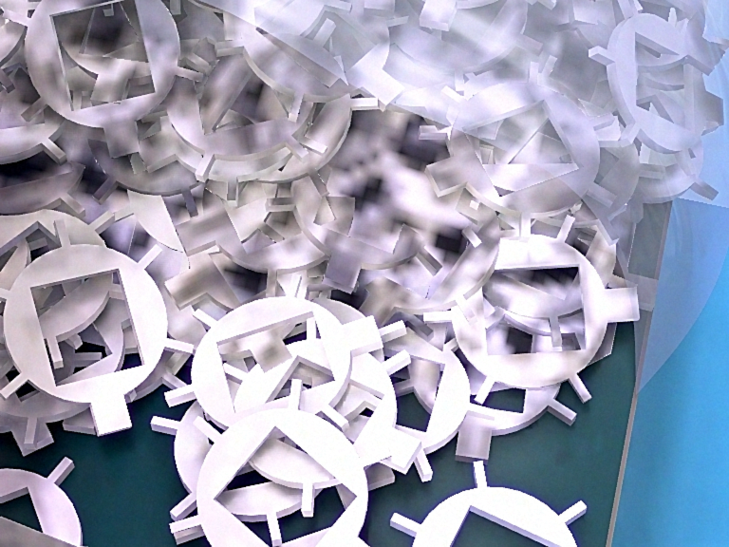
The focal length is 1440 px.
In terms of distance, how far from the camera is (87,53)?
1.188ft

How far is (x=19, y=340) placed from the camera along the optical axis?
0.327m

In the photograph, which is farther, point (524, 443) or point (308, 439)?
point (524, 443)

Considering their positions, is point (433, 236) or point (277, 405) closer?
point (277, 405)

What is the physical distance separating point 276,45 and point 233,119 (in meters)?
0.021

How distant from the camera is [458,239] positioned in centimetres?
35.5

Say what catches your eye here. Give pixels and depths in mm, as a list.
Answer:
- white ring (256, 311): 342 mm

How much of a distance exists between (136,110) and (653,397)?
93.9cm

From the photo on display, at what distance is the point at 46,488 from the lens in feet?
1.077

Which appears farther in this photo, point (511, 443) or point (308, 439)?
point (511, 443)

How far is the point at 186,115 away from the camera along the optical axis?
35.2 cm

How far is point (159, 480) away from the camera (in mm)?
333

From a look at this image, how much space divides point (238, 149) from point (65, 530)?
0.098 meters

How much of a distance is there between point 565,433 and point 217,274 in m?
0.092

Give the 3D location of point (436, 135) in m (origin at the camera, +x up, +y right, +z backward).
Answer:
(0.035, 0.018, -0.360)

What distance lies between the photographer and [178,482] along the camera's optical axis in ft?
1.093

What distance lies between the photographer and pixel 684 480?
3.884 ft

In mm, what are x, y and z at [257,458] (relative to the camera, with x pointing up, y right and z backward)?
(-41, -24, -322)
